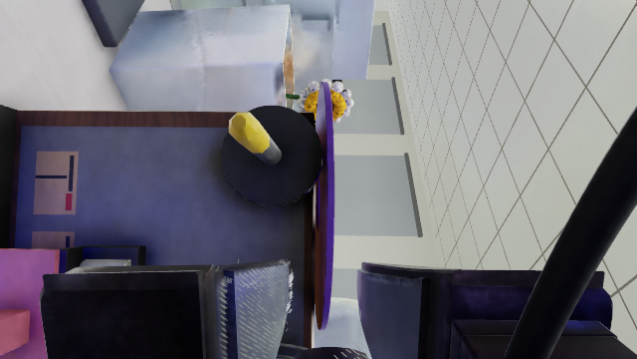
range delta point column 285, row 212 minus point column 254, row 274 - 10.1 cm
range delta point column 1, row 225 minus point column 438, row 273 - 11.5 cm
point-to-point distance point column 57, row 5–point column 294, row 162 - 17.9 cm
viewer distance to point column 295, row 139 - 17.7 cm
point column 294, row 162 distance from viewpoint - 17.6 cm
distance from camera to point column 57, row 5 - 23.6 cm
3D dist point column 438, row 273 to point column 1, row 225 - 20.3 cm
